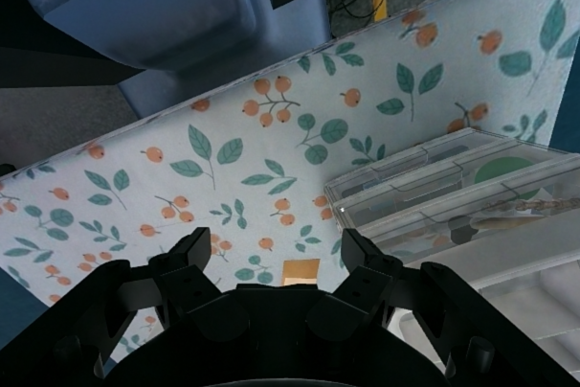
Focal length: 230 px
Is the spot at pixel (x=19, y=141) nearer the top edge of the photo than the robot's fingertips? yes
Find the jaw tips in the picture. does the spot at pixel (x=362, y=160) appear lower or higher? higher
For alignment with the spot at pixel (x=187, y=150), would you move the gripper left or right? left
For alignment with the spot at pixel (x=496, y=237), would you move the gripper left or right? right
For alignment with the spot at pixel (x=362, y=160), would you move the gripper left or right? right
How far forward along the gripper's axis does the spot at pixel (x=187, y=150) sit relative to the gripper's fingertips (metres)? 0.179 metres
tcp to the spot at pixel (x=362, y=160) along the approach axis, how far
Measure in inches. 7.3 inches
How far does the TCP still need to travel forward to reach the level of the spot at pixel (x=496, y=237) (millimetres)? 5 millimetres
